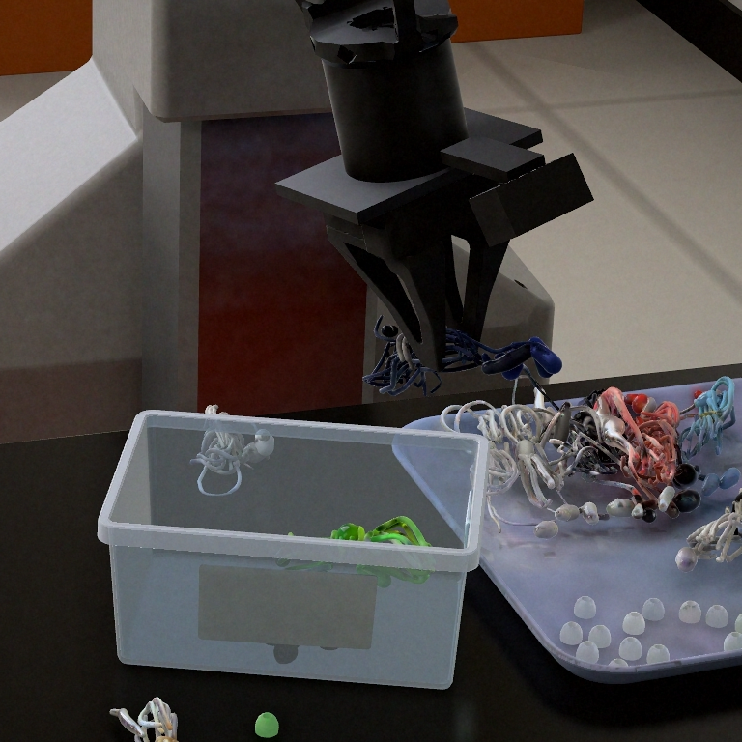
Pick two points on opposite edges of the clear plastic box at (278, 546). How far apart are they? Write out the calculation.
Real span ≈ 17.0 cm
Edge pixels: (97, 532), (479, 563)
Span in the image = √((479 - 97)² + (563 - 532)²) = 383 px
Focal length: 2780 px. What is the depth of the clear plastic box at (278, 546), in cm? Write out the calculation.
Distance = focal length × real span / span in the image = 2780 × 17.0 / 383 = 123.4 cm
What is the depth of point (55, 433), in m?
1.809
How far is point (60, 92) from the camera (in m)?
1.916
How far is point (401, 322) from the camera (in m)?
1.268
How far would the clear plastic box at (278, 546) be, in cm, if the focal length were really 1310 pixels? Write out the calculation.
Distance = focal length × real span / span in the image = 1310 × 17.0 / 383 = 58.1 cm
